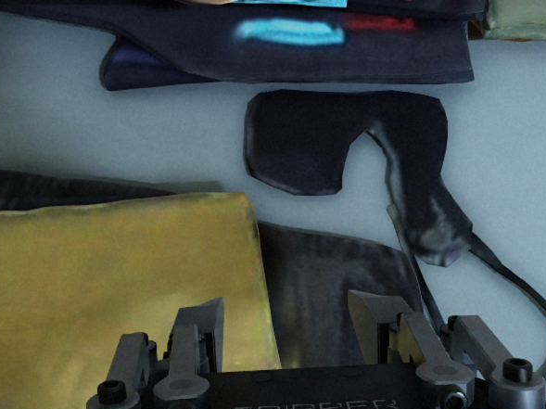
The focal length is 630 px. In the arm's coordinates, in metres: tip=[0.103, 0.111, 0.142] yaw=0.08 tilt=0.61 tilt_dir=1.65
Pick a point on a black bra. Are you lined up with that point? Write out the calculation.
Black bra: at (313, 143)
Where the gripper would land if lowered straight down: (282, 328)
Offset right in the image ≈ 0.023 m
Offset up in the image ≈ 0.098 m
Image right, in the arm's axes = (cos(yaw), sin(yaw)) = (cos(0.08), sin(0.08)) = (0.997, 0.080)
Image up, in the arm's axes = (-sin(yaw), cos(yaw)) = (-0.080, 0.997)
Move = offset right * image right + offset up * image up = 0.023 * (0.997, 0.080) + 0.098 * (-0.080, 0.997) = (0.015, 0.100) m
New position = tip + move = (0.103, 0.111) + (0.015, 0.100) = (0.118, 0.211) m
Distance to move = sqrt(0.015^2 + 0.100^2) = 0.101 m
Lined up (within 0.02 m)? 0.101 >= 0.02, so no
